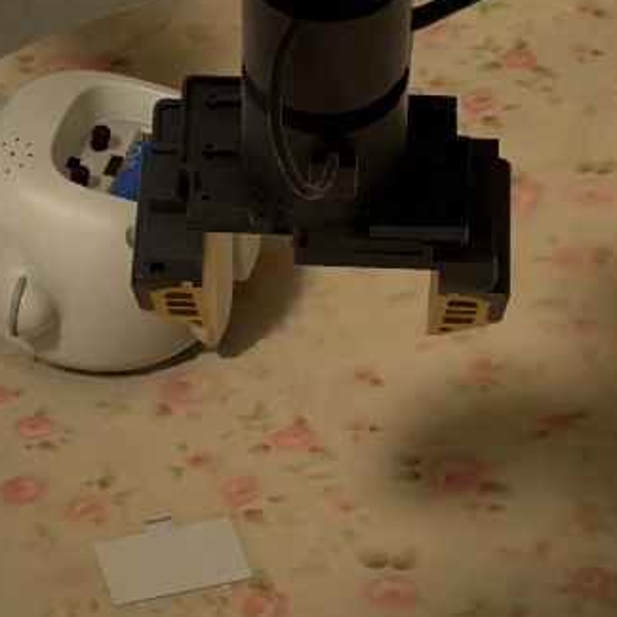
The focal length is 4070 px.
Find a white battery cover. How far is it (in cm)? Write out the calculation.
Position in the image: (208, 555)
Edges: (101, 570), (239, 543)
Span in pixels = √((239 − 101)² + (570 − 543)²) = 141 px
Real span ≈ 5.6 cm
Depth = focal length × real span / span in pixels = 4070 × 5.6 / 141 = 161.6 cm
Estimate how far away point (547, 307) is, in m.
1.726
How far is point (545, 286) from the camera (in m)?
1.737
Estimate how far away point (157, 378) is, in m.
1.692
